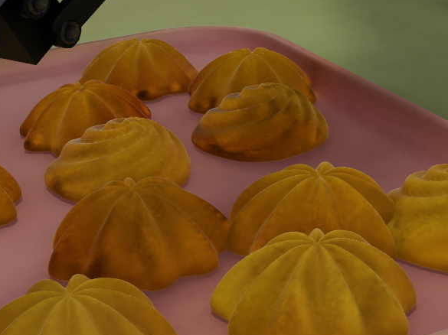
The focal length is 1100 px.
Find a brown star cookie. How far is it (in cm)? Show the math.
Location: (148, 255)
Endpoints: (60, 223), (226, 242)
Apparent span = √((226 − 60)² + (242 − 223)²) = 167 px
True span ≈ 4.1 cm
Distance from the camera = focal length × true span ÷ apparent span = 1100 × 4.1 ÷ 167 = 27.0 cm
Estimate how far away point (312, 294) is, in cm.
22.6
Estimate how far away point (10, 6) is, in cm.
20.5
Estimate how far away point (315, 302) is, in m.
0.225
